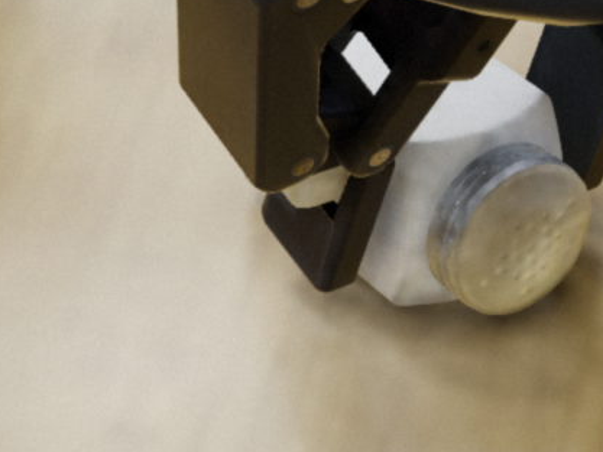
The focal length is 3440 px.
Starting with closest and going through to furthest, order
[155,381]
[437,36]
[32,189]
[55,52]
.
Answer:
[437,36] < [155,381] < [32,189] < [55,52]

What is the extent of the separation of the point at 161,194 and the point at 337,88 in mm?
87

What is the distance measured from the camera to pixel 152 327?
2.051 ft

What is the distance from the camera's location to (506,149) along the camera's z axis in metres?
0.61

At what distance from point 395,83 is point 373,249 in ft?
0.20

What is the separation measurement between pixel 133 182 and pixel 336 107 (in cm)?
9.6

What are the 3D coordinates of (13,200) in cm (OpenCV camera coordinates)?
(-5.5, -0.5, 66.3)

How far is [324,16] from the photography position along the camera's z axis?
0.54 metres

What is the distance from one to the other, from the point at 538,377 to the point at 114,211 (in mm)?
96

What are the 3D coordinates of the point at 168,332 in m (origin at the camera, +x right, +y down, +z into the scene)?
(-0.024, 0.019, 0.623)

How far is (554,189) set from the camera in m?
0.61

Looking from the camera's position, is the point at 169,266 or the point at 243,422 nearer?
the point at 243,422

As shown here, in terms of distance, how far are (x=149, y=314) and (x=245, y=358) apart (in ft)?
0.07

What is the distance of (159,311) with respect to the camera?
2.065 ft

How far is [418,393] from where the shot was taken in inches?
23.89

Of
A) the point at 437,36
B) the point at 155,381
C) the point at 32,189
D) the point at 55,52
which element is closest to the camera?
the point at 437,36

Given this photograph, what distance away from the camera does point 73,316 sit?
0.63 metres

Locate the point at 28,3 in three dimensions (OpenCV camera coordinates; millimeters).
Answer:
(-58, -47, 730)

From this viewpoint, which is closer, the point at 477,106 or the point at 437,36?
the point at 437,36

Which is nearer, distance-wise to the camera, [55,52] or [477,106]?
[477,106]

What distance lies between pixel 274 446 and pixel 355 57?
0.08 meters

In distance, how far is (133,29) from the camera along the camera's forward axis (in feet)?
2.36

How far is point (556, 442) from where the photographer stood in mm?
594
